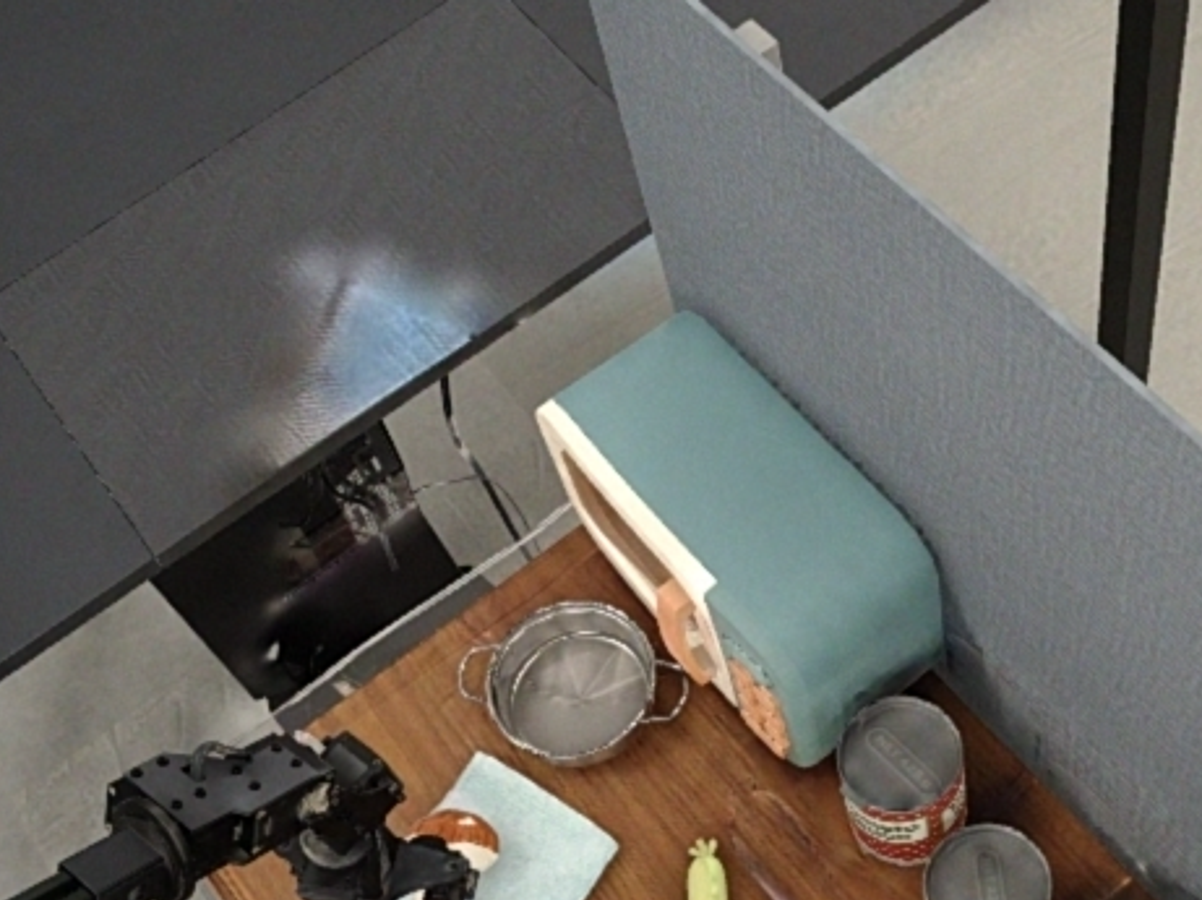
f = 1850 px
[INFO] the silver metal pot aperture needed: 10.1 centimeters
